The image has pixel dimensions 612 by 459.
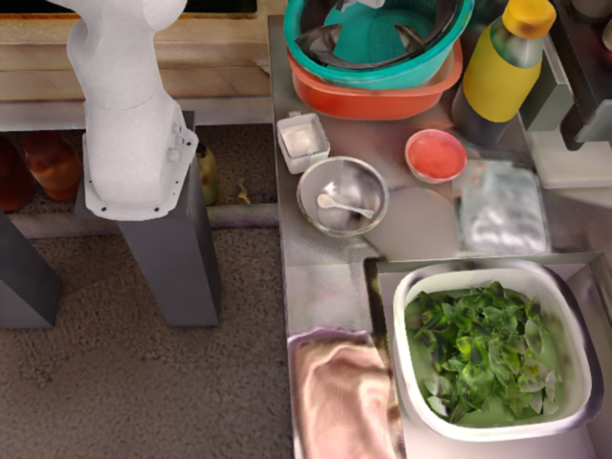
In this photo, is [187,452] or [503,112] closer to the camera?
[503,112]

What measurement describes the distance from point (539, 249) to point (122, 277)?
1.209m

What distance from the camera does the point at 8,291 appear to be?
1.287 m

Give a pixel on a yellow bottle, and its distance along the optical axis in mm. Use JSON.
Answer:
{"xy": [474, 105], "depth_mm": 830}

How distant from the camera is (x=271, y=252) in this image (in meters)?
1.678

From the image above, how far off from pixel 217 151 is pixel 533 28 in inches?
44.24

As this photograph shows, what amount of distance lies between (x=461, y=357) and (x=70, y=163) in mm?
1161

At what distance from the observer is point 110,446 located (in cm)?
139.4

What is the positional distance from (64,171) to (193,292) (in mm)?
501

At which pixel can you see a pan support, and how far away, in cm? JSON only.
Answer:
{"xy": [313, 11], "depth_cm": 86.7}

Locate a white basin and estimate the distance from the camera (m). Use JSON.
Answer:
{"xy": [582, 409], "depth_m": 0.705}

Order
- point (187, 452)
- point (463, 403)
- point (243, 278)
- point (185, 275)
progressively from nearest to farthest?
point (463, 403)
point (185, 275)
point (187, 452)
point (243, 278)

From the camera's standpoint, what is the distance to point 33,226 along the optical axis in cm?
159.7

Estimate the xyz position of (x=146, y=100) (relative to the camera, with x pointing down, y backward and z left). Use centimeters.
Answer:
(-18.3, -77.3, 22.6)

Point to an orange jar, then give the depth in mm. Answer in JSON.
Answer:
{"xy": [68, 175], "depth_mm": 1481}

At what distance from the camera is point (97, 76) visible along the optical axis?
705 mm

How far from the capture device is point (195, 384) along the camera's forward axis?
4.849 feet

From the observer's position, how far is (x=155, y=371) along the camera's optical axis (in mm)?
1489

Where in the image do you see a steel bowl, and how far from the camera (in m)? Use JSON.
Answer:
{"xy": [344, 178], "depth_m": 0.822}

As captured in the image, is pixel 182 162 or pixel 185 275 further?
pixel 185 275

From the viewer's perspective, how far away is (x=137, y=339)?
1528 mm

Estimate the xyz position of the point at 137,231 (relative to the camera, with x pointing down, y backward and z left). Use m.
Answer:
(0.005, -1.049, 0.325)
